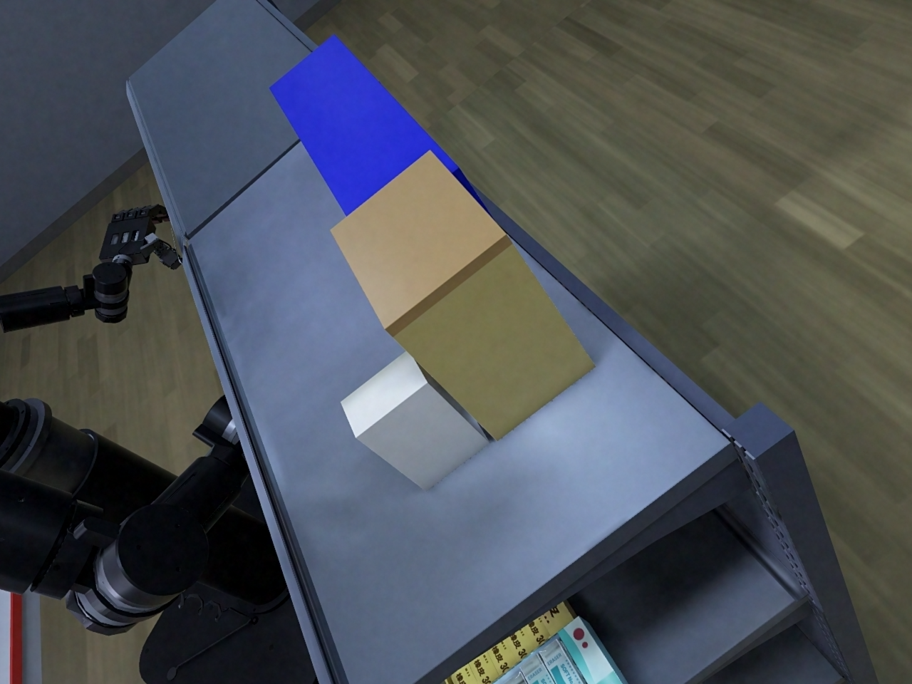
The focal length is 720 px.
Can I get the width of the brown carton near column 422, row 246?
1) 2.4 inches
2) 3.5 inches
2
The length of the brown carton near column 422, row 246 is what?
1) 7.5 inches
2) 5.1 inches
1
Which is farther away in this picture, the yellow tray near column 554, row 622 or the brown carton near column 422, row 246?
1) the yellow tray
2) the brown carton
1
